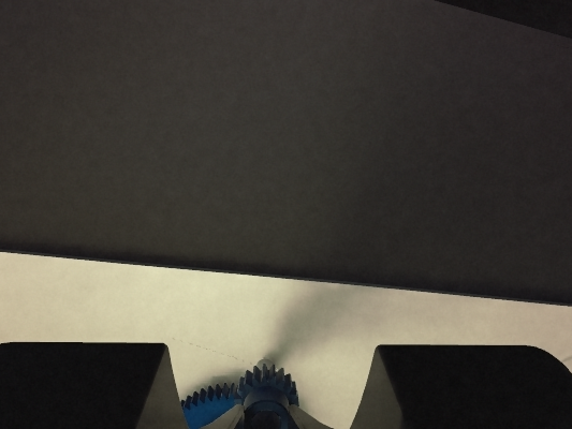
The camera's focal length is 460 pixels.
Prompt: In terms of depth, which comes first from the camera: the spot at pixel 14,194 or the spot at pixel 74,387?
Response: the spot at pixel 74,387

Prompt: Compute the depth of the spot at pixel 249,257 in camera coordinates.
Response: approximately 192 mm

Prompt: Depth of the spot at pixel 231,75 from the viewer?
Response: approximately 187 mm

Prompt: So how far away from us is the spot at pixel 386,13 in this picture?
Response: approximately 188 mm

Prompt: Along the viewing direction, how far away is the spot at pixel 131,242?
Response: approximately 189 mm

